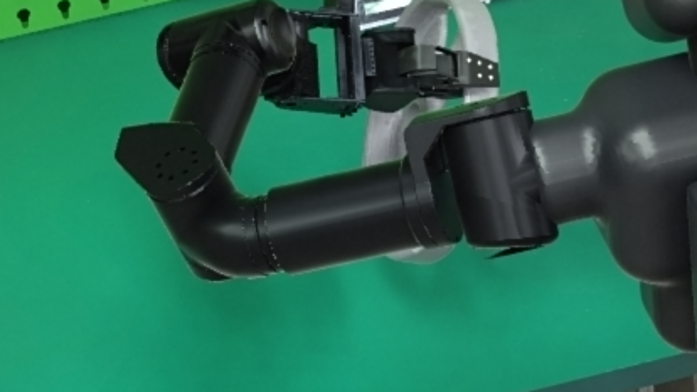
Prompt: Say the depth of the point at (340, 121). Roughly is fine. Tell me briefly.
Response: The point at (340, 121) sits about 16 ft away.

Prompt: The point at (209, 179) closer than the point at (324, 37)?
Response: yes

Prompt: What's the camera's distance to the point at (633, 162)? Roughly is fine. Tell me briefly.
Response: The depth is 12 ft.

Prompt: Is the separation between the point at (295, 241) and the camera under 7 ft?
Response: no

